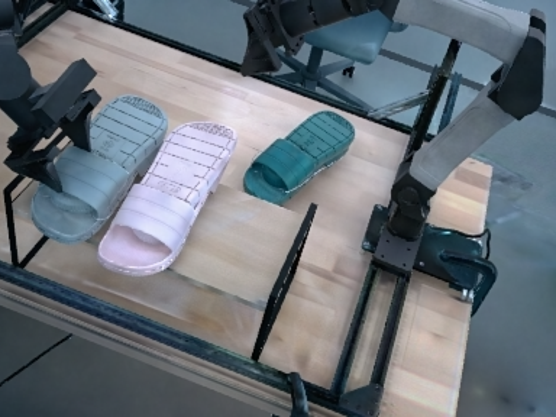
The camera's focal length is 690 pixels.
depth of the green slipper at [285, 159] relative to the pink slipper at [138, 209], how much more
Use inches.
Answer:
Around 13.8 inches
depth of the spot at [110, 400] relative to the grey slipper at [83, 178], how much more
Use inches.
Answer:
Around 35.8 inches
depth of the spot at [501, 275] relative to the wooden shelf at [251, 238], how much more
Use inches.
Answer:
Around 56.7 inches
